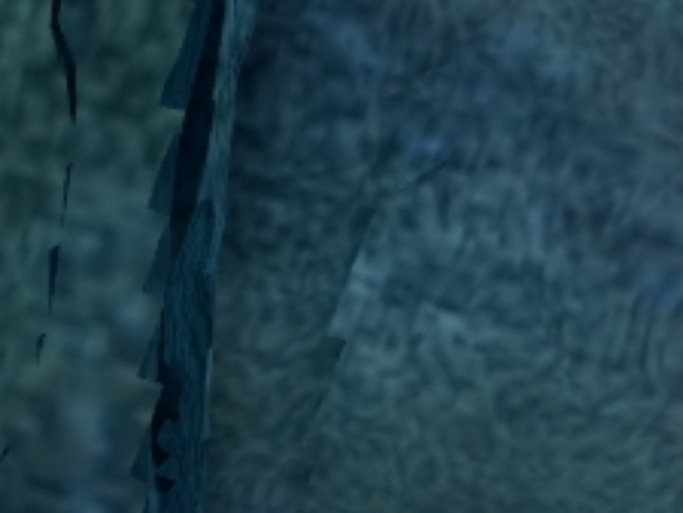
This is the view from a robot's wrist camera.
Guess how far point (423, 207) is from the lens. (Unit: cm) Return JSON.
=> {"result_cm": 13.4}
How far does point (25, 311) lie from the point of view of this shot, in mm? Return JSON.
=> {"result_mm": 106}
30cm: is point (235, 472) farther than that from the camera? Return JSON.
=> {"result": false}
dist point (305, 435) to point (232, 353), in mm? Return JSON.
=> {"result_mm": 13}
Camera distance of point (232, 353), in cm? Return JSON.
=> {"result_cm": 14.2}
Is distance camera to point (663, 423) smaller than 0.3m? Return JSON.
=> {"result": true}
